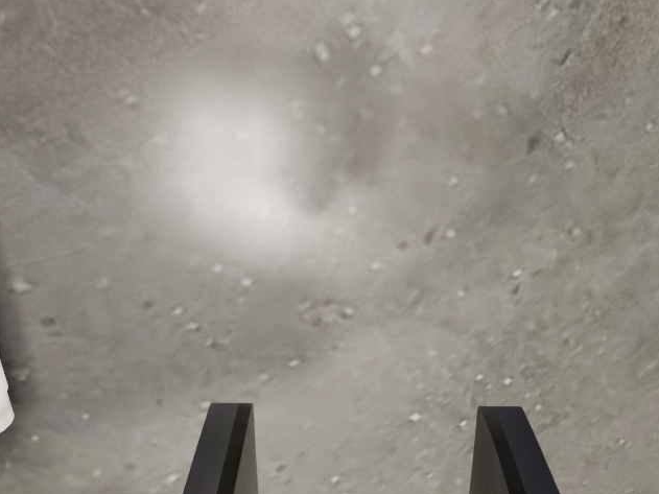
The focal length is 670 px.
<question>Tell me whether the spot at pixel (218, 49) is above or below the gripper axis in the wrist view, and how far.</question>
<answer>Around 62 millimetres up, I think.</answer>
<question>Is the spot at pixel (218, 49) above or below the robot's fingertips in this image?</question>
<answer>In the image, the spot at pixel (218, 49) is above the robot's fingertips.</answer>
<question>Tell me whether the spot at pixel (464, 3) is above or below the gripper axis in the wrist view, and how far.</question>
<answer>Around 74 millimetres up, I think.</answer>
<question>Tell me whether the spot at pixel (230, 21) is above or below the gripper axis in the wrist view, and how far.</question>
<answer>Around 69 millimetres up, I think.</answer>
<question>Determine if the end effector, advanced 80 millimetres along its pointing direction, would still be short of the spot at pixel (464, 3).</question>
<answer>Yes</answer>
